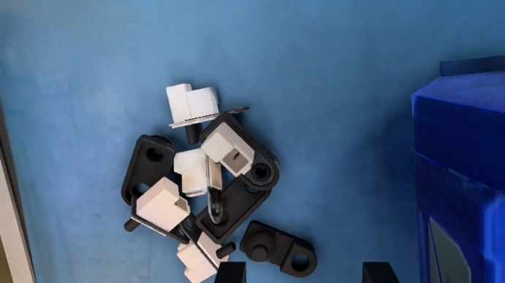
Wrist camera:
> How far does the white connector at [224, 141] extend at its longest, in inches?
About 1.8 in
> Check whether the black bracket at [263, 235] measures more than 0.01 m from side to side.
Yes
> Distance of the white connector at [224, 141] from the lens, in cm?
About 14.1 cm
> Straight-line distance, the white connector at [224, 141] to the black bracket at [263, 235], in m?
About 0.071 m
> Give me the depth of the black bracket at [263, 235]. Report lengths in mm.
About 179 mm
